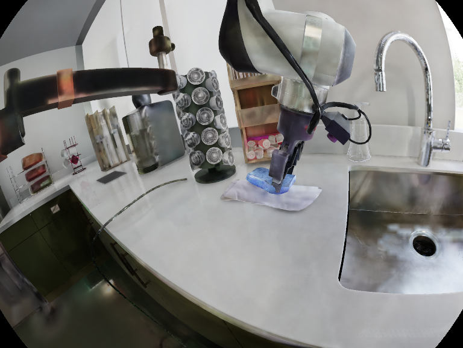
camera depth of the upright rectangular holder seen at (94,118):
114 cm.
width of the coffee pod carousel in scene:
15 cm.
